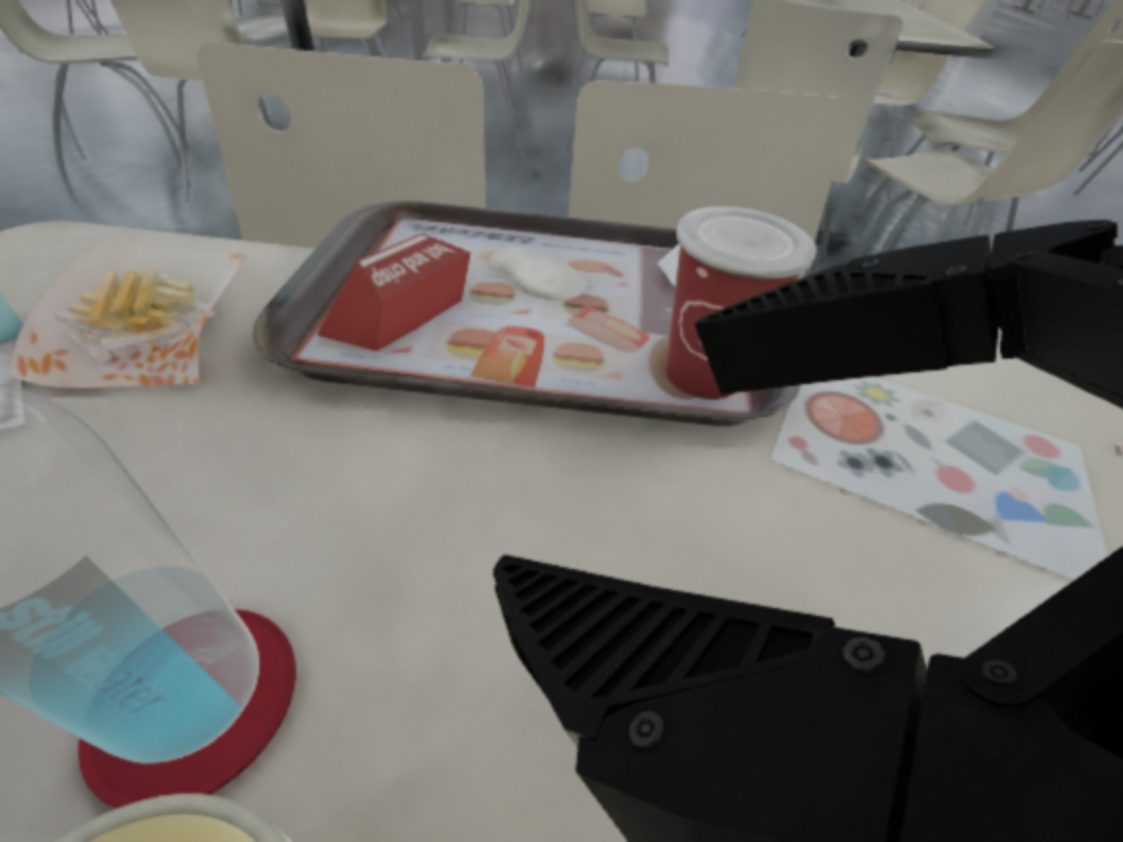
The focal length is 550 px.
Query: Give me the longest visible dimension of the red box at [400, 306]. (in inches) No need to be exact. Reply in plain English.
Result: It's 6 inches long.
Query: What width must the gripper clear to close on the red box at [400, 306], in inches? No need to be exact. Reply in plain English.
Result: About 3 inches, judging by the image.
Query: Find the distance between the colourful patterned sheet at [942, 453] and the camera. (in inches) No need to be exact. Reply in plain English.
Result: I'd say 16 inches.
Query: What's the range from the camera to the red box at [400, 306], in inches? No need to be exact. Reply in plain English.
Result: I'd say 18 inches.
